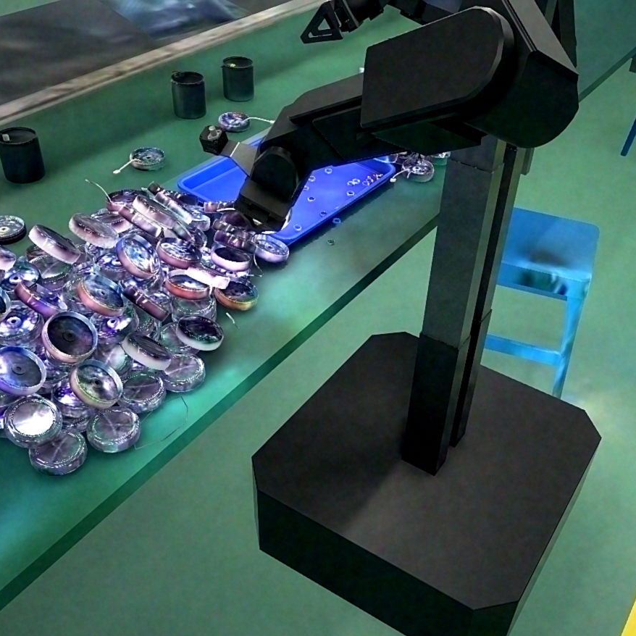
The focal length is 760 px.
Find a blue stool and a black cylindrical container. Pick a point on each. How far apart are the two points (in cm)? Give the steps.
Blue stool: pixel (540, 255), depth ≈ 191.6 cm
Black cylindrical container: pixel (187, 106), depth ≈ 154.6 cm
Gap across the image ≈ 83.5 cm
Depth gap = 191.6 − 154.6 = 37.0 cm
Total distance = √(gap across the image² + depth gap²) = √(83.5² + 37.0²) = 91.3 cm
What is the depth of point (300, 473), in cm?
155.1
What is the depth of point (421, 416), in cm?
149.6
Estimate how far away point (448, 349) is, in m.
1.359
